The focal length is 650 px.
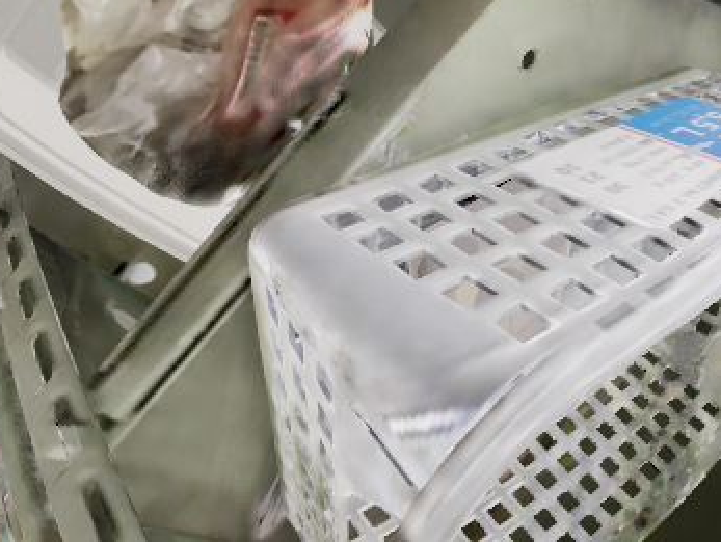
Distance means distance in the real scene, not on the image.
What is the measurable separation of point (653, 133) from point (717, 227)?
0.200 ft

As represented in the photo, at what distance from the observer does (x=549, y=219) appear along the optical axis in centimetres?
16.3

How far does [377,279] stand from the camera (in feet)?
0.477

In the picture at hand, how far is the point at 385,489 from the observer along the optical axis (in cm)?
13.5

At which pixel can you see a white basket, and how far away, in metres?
(422,368), 0.124 metres

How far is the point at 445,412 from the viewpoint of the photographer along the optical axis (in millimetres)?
117

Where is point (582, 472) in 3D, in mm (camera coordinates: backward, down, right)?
(-300, 101, 110)

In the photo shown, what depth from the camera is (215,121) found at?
0.363m

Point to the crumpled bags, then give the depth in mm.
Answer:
(150, 17), 333 mm

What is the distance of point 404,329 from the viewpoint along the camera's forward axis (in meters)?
0.131

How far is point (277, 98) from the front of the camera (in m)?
0.387

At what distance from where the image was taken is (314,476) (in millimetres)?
193

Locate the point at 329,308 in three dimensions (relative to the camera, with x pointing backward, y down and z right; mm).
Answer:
(-148, 9, -7)
